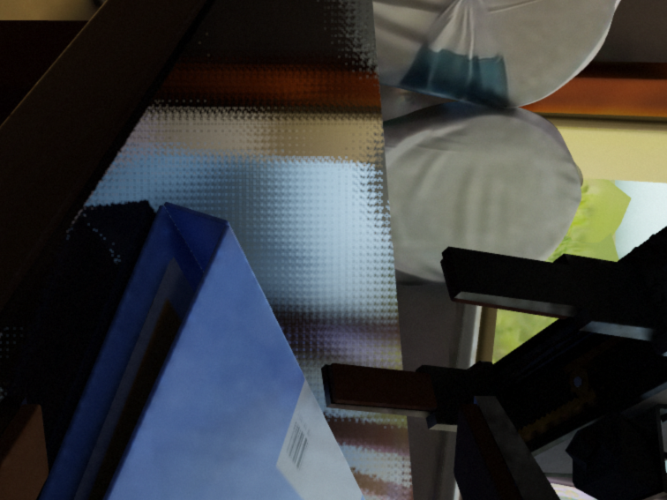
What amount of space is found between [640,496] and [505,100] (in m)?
1.120

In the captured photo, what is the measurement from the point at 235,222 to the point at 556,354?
149 millimetres

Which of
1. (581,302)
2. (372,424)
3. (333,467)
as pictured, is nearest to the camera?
(581,302)

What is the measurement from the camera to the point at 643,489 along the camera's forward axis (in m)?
0.253

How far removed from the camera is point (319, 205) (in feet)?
1.115

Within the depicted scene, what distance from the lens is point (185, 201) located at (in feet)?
0.649

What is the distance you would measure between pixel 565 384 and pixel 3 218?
229mm

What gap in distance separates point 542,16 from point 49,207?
1156 mm

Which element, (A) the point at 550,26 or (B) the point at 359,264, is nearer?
(B) the point at 359,264

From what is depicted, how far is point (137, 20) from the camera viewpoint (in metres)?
0.195

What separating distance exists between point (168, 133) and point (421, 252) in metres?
1.350

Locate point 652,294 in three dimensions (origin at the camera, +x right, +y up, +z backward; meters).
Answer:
(0.108, -0.015, -0.249)

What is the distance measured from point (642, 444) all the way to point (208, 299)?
0.587ft

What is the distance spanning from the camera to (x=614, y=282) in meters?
0.244

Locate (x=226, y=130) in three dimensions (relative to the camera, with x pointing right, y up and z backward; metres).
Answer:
(-0.034, 0.038, -0.221)

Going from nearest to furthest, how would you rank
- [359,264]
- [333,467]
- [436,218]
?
[333,467] → [359,264] → [436,218]

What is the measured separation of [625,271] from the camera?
25.0 cm

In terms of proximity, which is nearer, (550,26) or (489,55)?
(550,26)

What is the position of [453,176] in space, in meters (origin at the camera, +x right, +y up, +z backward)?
(0.233, 0.142, -1.385)

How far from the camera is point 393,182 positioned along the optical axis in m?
1.394

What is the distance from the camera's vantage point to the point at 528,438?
304 millimetres

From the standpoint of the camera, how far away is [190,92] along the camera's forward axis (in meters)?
0.193
